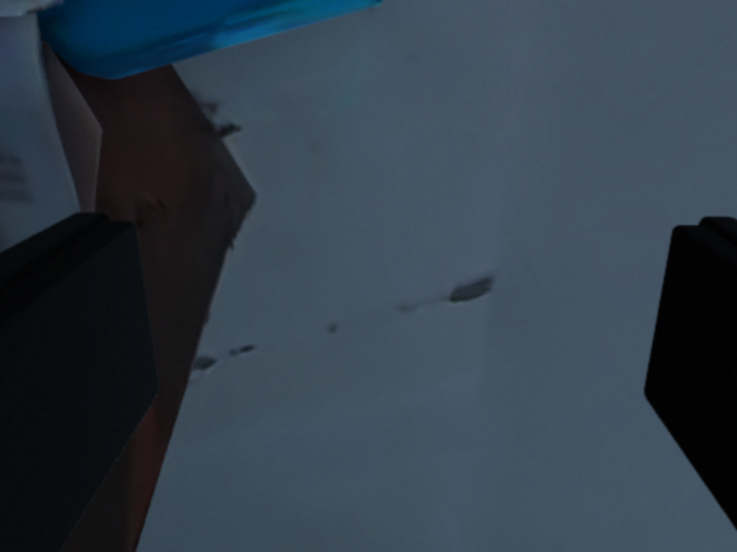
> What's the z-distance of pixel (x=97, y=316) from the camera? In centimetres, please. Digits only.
6.3
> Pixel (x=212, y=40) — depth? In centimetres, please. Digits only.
20.1
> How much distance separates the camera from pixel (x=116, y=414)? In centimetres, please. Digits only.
6.8
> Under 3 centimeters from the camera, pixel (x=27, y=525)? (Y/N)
N.
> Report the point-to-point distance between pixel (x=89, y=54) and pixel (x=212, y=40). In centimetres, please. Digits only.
3.8
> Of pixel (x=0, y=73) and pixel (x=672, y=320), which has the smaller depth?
pixel (x=672, y=320)
